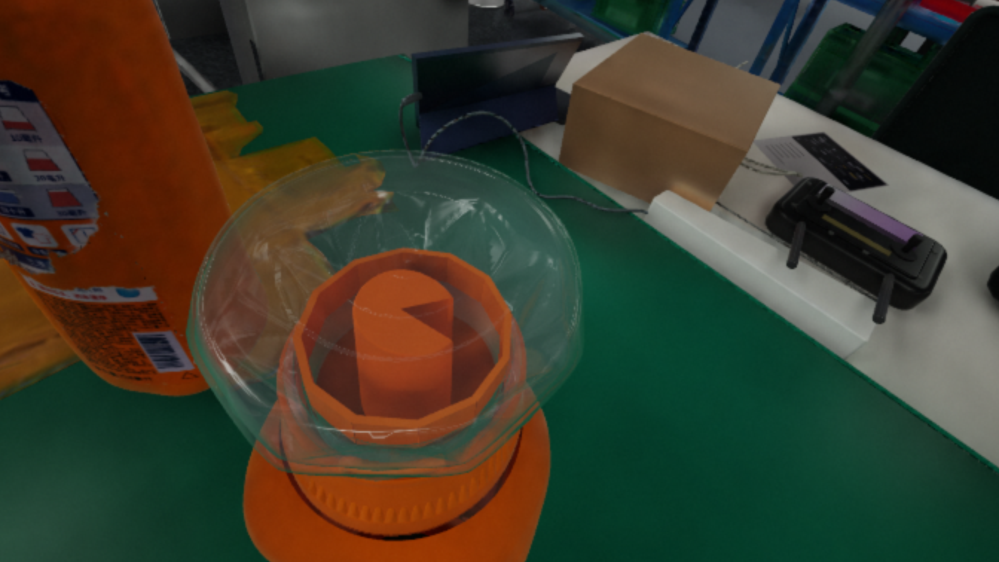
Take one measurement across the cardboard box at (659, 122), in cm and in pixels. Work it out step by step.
True size ≈ 21.1 cm
Opposite edges: (572, 90), (746, 155)
Size in pixels = √((746 − 572)² + (155 − 90)²) = 186 px
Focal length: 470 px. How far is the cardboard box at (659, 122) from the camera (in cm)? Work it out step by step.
Depth = focal length × true size / size in pixels = 470 × 21.1 / 186 = 53.3 cm
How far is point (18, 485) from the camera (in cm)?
28.6
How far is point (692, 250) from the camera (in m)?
0.566
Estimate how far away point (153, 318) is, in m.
0.212
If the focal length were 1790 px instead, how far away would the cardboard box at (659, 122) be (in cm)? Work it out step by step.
Depth = focal length × true size / size in pixels = 1790 × 21.1 / 186 = 203.1 cm
